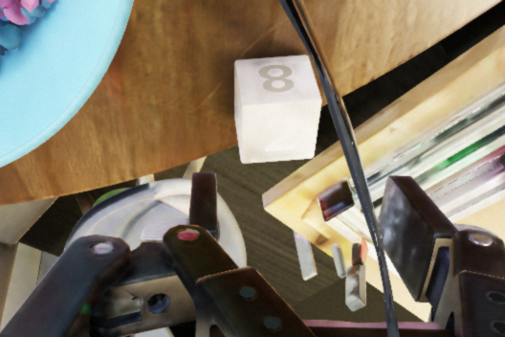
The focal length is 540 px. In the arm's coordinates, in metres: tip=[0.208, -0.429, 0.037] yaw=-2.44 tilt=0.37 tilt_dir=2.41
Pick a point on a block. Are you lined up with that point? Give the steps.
Block: pixel (292, 99)
Spot straight below the gripper: (277, 115)
Error right in the image ≈ 0.005 m
Error up in the image ≈ 0.005 m
Image right, in the arm's axes = (cos(yaw), sin(yaw)) = (cos(-2.44), sin(-2.44)) = (-0.764, -0.645)
Image up, in the arm's axes = (-sin(yaw), cos(yaw)) = (0.645, -0.764)
Move = error right * image right + error up * image up = 0.005 * (-0.764, -0.645) + 0.005 * (0.645, -0.764) = (-0.001, -0.007) m
New position = tip + move = (0.208, -0.429) + (-0.001, -0.007) = (0.207, -0.436) m
Distance to move = sqrt((-0.001)^2 + (-0.007)^2) = 0.007 m
Lined up (within 0.02 m)? 0.007 < 0.02, so yes
